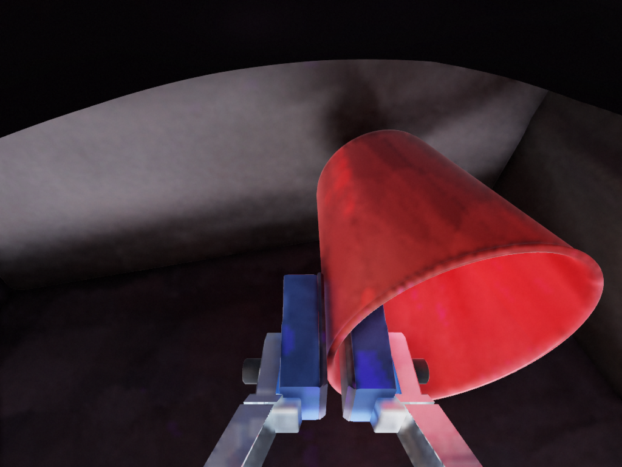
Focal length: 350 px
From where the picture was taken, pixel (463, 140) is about 19 cm away.
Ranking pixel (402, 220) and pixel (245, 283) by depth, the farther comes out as pixel (245, 283).
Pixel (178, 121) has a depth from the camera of 16 cm.
